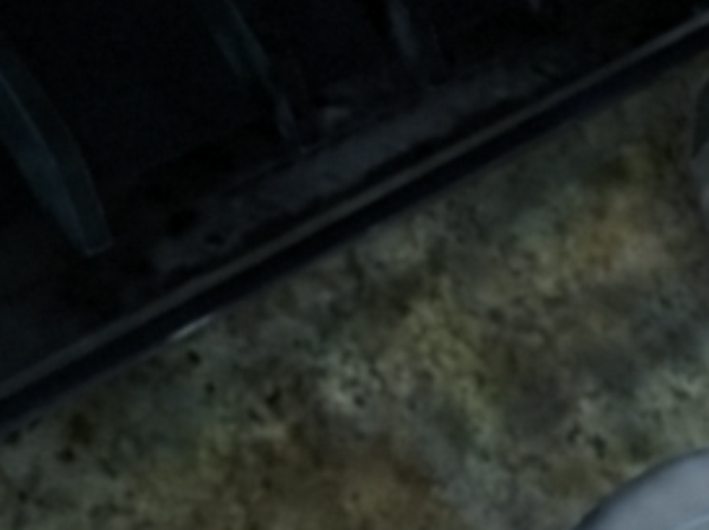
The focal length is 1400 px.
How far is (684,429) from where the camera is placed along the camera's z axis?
0.356 meters

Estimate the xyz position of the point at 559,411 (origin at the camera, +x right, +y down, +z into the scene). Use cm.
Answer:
(5.0, 3.6, 34.2)

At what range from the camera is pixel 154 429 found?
0.297m

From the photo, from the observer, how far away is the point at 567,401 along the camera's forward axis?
1.129ft

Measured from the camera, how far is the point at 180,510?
0.291 m

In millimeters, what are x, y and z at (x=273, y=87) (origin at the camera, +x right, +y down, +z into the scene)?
(-18, -40, 311)

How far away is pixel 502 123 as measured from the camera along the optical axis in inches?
13.81

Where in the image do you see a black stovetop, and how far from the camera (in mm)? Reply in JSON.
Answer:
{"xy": [32, 294], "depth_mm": 272}

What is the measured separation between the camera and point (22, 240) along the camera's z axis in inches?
10.97

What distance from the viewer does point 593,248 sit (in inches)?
14.53

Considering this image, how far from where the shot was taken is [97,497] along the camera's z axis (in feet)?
0.936
